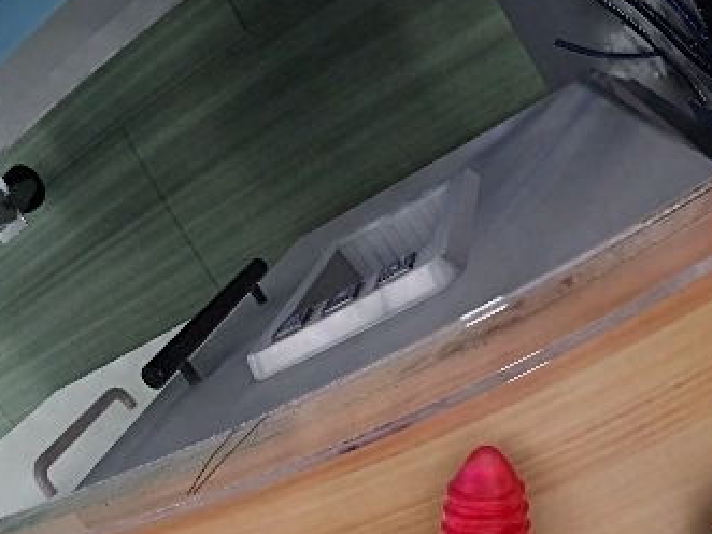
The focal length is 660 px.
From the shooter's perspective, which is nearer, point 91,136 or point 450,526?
point 450,526

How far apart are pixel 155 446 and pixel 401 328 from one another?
138 millimetres

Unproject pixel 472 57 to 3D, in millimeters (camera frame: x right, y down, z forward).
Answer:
(113, -206, 613)

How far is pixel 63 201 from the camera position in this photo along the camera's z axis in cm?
78.0

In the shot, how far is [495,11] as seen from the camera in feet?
1.941

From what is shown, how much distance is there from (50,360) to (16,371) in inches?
3.37

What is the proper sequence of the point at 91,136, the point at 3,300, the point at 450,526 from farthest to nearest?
the point at 3,300
the point at 91,136
the point at 450,526

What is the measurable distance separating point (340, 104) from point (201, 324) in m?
0.344

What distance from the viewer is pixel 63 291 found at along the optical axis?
829 mm

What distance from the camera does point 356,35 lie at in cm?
63.0

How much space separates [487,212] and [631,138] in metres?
0.085

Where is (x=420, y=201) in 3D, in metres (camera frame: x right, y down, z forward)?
(0.041, -0.042, 0.418)

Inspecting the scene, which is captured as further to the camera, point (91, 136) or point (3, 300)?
point (3, 300)

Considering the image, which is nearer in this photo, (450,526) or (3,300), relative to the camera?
(450,526)

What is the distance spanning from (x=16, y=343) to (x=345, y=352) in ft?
2.613

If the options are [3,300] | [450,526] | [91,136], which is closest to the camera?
[450,526]

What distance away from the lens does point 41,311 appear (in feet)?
2.793

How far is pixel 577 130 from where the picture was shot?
381 millimetres

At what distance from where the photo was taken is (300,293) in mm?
374

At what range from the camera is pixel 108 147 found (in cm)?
73.8

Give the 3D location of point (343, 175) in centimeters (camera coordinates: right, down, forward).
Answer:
(-1.4, -9.6, 68.5)

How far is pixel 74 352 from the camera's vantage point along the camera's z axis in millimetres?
861

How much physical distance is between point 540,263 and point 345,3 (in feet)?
1.569
